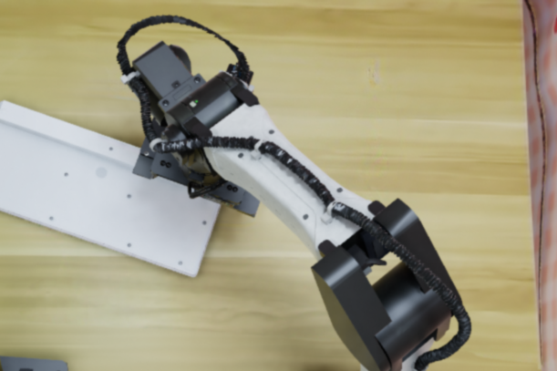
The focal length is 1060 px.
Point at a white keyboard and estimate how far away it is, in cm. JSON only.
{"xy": [3, 177], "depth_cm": 122.9}
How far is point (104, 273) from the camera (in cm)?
123.4
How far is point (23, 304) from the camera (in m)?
1.22
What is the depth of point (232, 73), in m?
1.11
